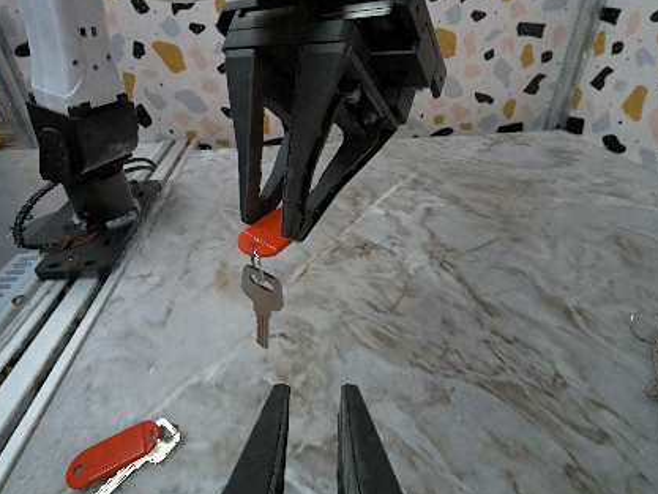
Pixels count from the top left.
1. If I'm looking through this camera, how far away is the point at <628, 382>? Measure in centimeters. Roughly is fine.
About 26 centimeters.
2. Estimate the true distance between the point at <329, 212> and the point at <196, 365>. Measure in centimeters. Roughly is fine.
About 24 centimeters apart.
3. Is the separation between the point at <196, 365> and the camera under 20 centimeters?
no
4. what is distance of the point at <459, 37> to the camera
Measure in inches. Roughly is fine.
25 inches from the camera.
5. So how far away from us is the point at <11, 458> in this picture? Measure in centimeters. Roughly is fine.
Close to 22 centimeters.
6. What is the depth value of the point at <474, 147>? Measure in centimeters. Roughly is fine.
Maybe 62 centimeters.
